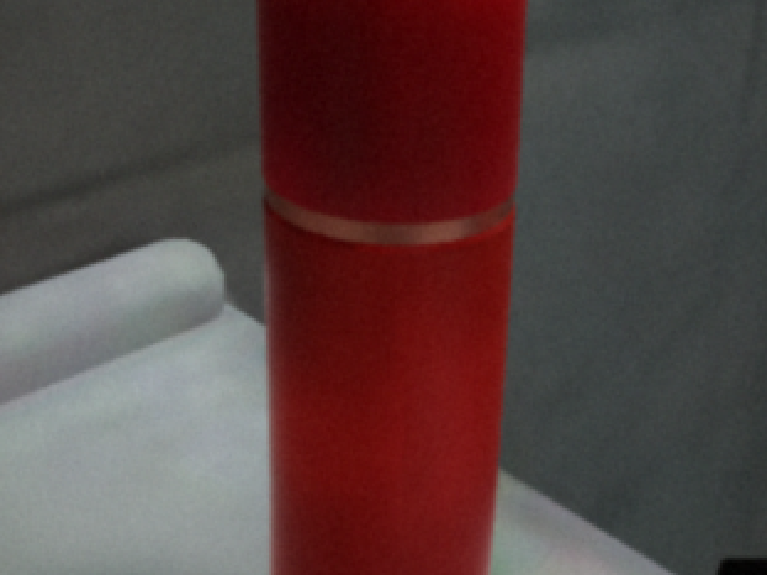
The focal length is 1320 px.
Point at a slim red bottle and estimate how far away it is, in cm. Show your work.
Location: (366, 544)
Endpoints: (269, 425), (500, 434)
Span in the image = √((500 − 269)² + (434 − 425)²) = 231 px
Actual span ≈ 3.3 cm
Distance = focal length × actual span / span in the image = 1320 × 3.3 / 231 = 18.9 cm
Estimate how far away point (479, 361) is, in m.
0.179
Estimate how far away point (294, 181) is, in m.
0.170
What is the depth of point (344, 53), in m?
0.159
